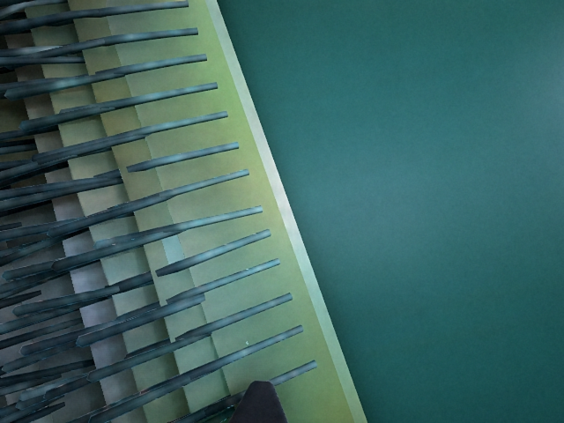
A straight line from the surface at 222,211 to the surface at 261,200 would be 11mm long.
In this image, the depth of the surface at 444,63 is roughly 134mm.
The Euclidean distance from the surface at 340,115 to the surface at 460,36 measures 43mm.
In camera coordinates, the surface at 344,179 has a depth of 128mm.
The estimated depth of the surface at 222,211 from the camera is 118mm.
